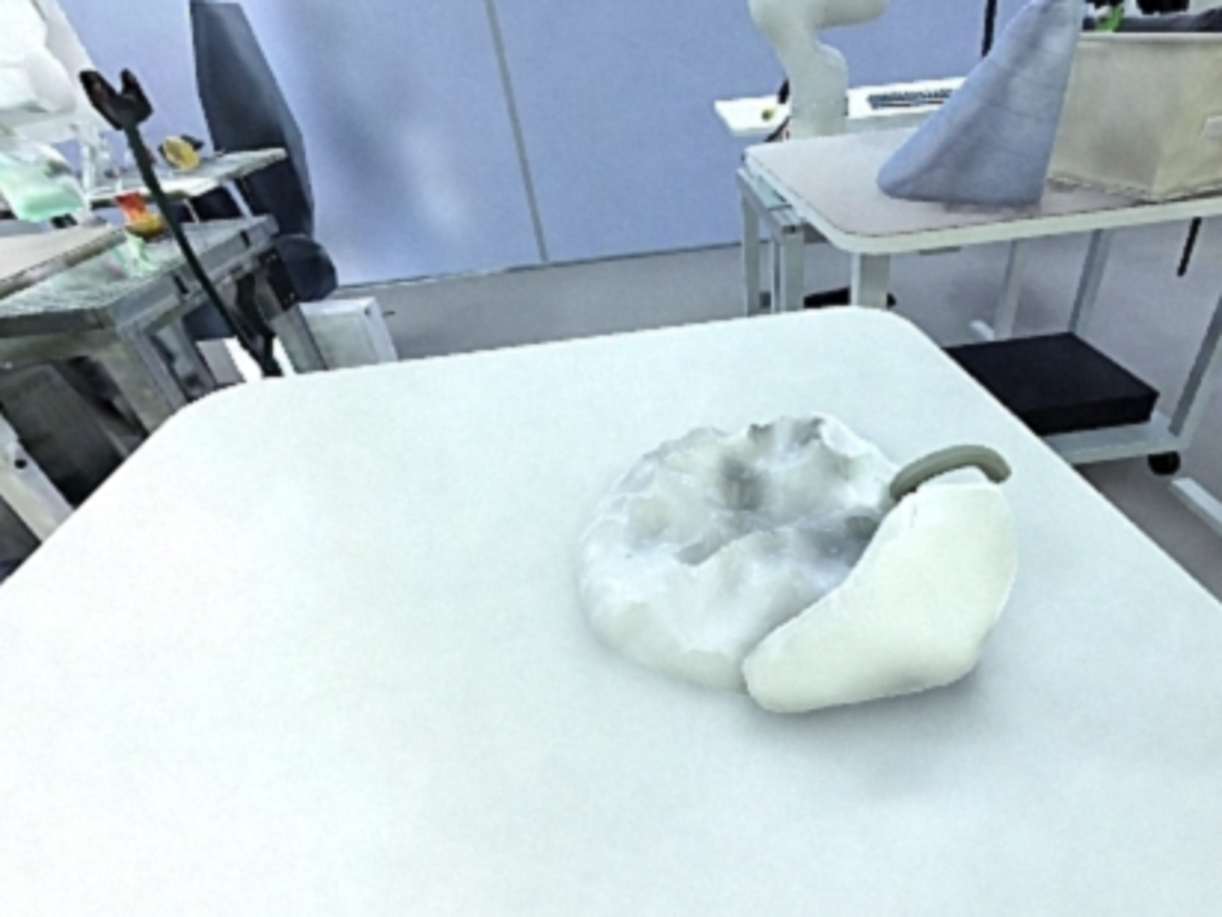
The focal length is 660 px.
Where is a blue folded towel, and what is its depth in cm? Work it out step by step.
Location: (986, 120)
Edge pixels: (968, 77), (1052, 153)
Apparent size = sqrt((1052 - 968)**2 + (153 - 77)**2) = 113 px
True size ~ 11.8 cm
Distance from the camera = focal length * true size / apparent size = 660 * 11.8 / 113 = 68.9 cm
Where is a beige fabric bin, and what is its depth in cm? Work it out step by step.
Location: (1199, 140)
Edge pixels: (1199, 32), (1210, 189)
Apparent size = sqrt((1210 - 1199)**2 + (189 - 32)**2) = 157 px
True size ~ 16.6 cm
Distance from the camera = focal length * true size / apparent size = 660 * 16.6 / 157 = 69.8 cm
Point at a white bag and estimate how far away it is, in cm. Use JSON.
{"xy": [811, 541], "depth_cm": 29.2}
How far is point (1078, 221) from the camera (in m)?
0.696
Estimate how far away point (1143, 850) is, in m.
0.206
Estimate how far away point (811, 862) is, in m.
0.211
